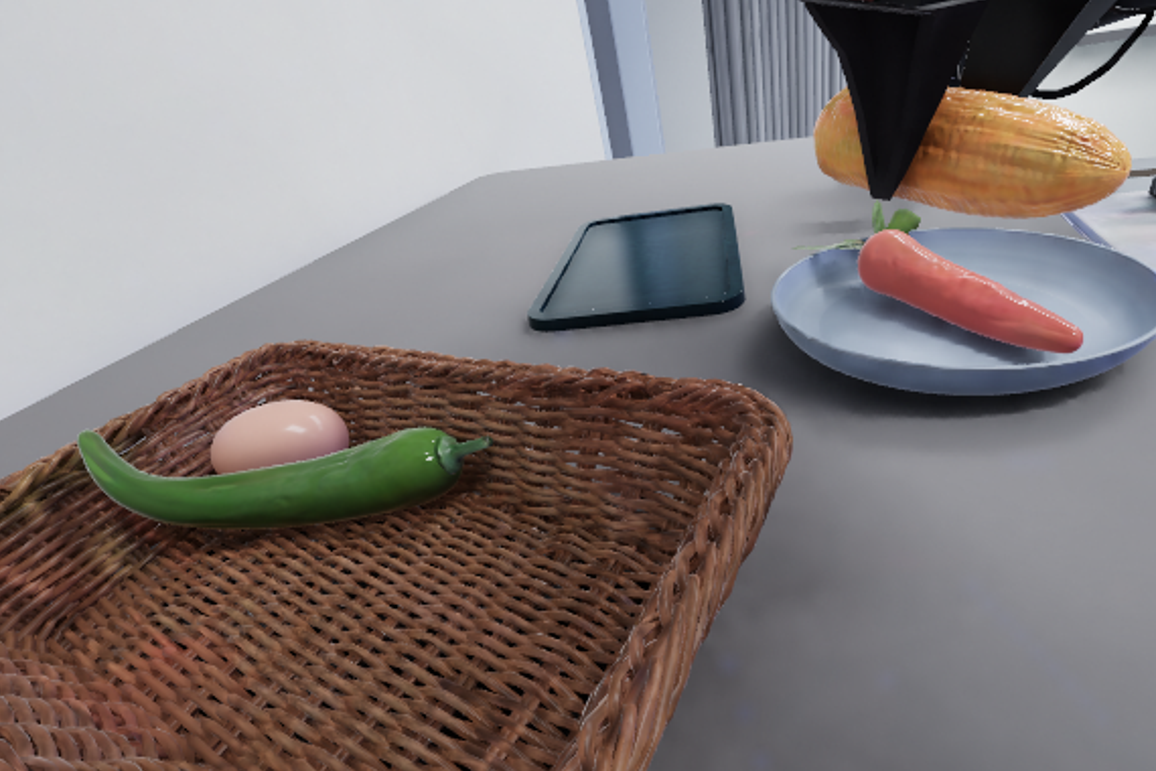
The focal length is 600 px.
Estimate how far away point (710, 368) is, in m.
0.357
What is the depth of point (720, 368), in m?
0.355
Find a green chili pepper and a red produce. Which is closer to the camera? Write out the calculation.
Green chili pepper: pixel (325, 492), depth ≈ 24.5 cm
Red produce: pixel (1025, 323), depth ≈ 29.5 cm
Comparison: 24.5 < 29.5
Answer: green chili pepper
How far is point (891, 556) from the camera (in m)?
0.219
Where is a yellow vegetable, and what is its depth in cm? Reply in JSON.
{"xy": [1065, 149], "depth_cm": 19.8}
